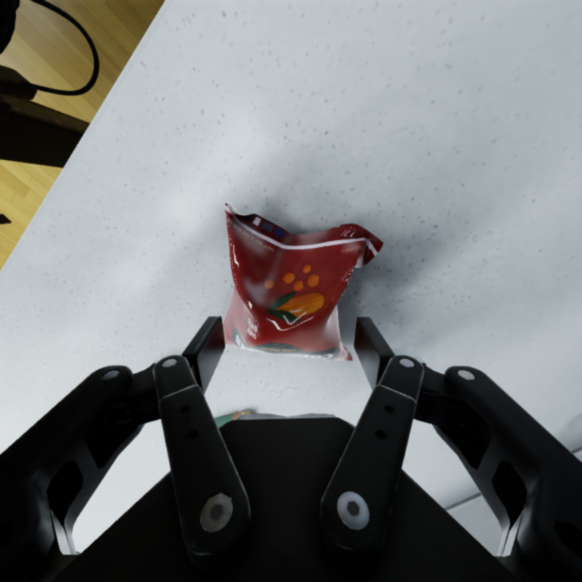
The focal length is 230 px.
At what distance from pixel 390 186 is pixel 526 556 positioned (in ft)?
0.671

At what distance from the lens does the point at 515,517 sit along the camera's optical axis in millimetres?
61

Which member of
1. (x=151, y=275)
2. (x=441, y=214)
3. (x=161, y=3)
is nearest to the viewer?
(x=441, y=214)

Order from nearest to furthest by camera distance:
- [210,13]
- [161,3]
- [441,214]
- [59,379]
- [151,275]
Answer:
[210,13] < [441,214] < [151,275] < [59,379] < [161,3]

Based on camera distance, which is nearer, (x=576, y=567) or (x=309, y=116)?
(x=576, y=567)

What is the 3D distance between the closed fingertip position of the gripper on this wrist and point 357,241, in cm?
7.0

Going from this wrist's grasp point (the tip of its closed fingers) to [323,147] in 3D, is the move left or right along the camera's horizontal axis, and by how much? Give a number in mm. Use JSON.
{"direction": "right", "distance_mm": 27}

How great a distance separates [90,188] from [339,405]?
329mm

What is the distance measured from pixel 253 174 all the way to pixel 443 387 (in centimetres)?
18.7

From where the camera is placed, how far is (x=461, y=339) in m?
0.245

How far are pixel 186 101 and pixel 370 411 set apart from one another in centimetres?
22.6

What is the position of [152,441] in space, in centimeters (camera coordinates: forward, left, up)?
(30.4, 18.1, -19.7)

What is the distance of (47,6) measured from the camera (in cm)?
26.2

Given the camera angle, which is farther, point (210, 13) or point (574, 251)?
point (574, 251)

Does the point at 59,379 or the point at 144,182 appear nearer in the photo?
the point at 144,182

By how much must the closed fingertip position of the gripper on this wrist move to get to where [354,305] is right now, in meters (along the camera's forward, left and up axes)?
(0.088, -0.064, 0.006)

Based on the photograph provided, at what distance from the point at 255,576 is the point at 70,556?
0.128ft

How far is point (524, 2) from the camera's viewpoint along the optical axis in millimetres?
151

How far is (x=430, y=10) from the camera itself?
153mm

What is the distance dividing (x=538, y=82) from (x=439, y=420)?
246mm

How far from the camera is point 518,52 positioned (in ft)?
0.526

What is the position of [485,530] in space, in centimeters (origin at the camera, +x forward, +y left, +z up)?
(31.4, -26.3, -32.3)

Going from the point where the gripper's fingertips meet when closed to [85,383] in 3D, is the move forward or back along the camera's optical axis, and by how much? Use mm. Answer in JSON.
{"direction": "back", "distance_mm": 65}

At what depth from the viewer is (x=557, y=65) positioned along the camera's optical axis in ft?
0.534

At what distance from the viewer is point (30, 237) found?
208 mm

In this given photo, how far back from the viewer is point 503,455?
2.50 inches

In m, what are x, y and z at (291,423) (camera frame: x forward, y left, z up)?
(0.067, 0.000, -0.039)
